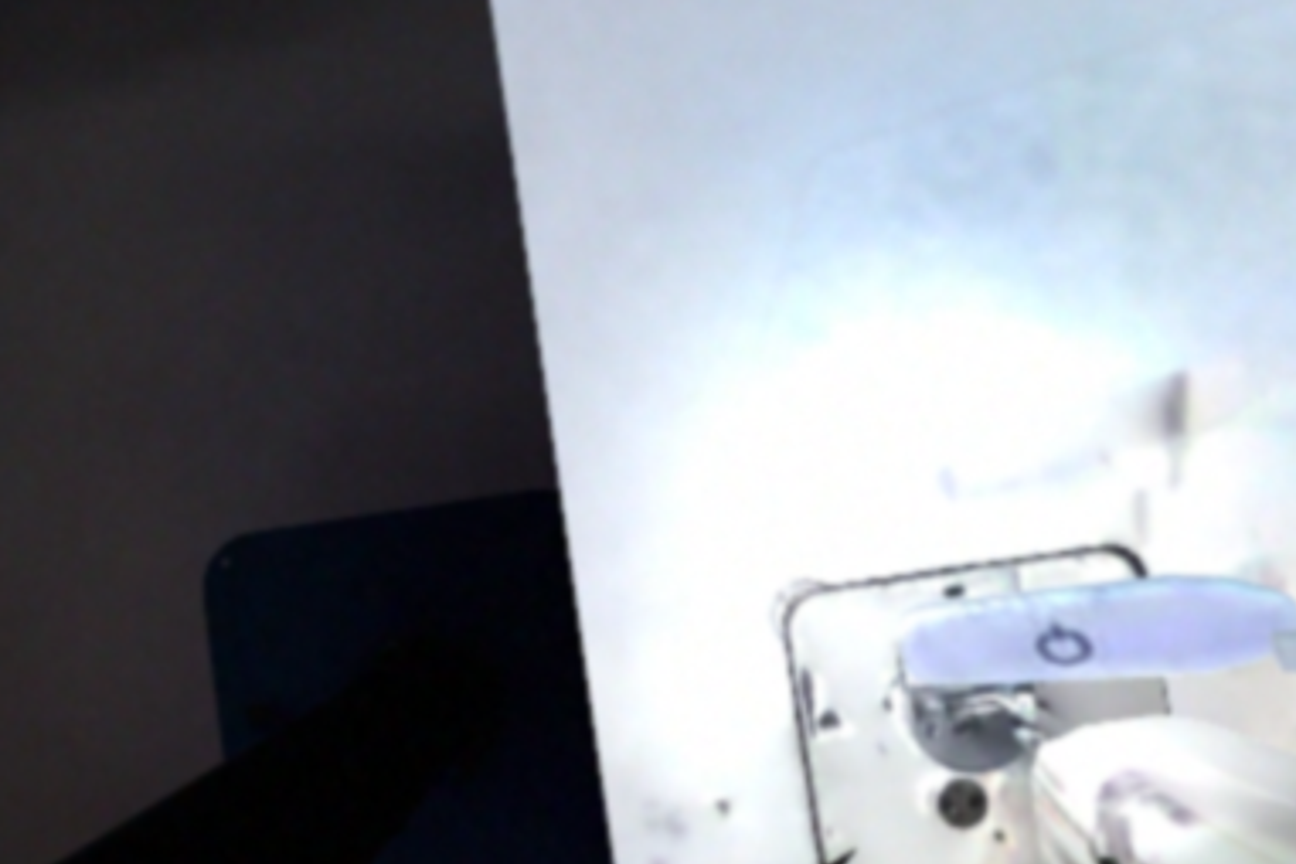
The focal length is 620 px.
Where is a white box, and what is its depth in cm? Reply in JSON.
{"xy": [1154, 644], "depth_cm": 14.1}
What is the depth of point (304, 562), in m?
0.818
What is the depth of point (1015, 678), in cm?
15.4
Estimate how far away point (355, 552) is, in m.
0.817
